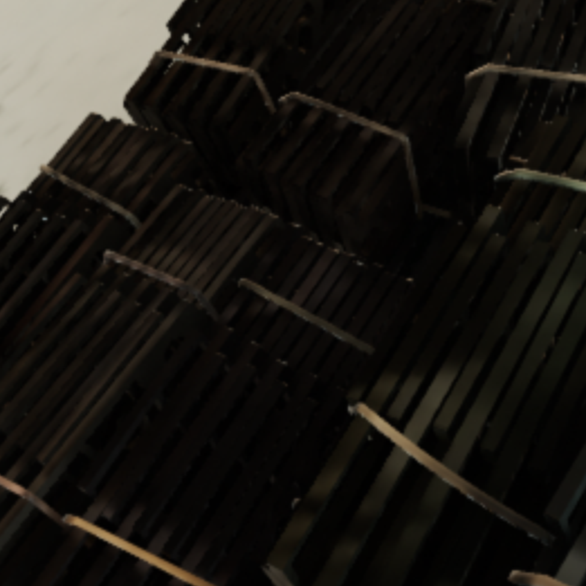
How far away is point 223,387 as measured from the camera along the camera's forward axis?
0.25 m

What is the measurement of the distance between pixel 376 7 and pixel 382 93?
0.124ft

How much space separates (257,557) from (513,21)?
17.1 centimetres

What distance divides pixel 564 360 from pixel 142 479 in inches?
4.35

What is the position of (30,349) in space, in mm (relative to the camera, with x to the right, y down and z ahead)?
(-72, 15, 280)

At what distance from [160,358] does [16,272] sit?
6.2cm

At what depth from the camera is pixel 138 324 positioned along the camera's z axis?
26.6 centimetres

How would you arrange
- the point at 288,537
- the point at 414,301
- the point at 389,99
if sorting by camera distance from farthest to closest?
the point at 389,99, the point at 414,301, the point at 288,537

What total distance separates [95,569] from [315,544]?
7.2 centimetres

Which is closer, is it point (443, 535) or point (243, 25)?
point (443, 535)

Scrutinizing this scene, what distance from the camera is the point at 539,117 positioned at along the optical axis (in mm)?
271

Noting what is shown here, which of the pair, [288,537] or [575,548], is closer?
[575,548]

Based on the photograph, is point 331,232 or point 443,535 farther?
point 331,232

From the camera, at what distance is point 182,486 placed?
0.24m

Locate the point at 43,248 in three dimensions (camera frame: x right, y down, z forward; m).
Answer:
(-0.075, -0.014, 0.305)

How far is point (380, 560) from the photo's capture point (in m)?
0.17

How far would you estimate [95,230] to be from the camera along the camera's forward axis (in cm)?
29.7

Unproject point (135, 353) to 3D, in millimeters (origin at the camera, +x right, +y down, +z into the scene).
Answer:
(-41, 16, 267)

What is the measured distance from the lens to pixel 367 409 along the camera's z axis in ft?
0.59

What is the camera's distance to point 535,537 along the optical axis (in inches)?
6.17

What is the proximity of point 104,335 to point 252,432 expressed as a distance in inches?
2.25

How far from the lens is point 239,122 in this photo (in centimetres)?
33.1

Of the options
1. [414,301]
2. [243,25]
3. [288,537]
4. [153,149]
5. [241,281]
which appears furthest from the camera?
[243,25]
